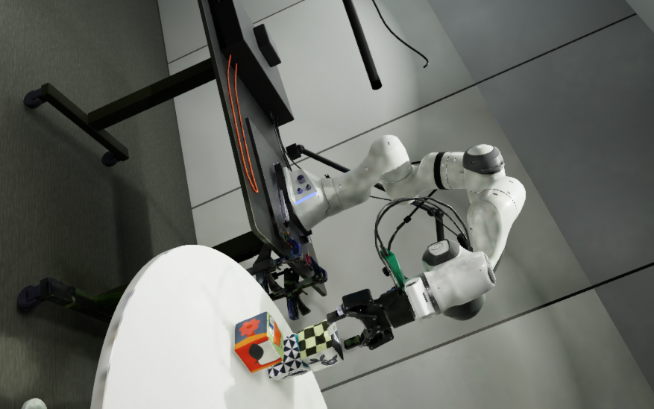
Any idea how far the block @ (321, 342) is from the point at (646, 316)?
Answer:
1.62 metres
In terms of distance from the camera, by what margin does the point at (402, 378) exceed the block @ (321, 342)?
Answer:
1.15 metres
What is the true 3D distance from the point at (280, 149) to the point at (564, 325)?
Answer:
1.39 metres
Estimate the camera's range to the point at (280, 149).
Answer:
2.15 metres
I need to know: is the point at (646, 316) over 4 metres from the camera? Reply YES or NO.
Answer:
NO
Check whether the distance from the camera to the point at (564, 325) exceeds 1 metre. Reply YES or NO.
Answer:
YES
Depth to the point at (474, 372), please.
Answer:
2.27 metres
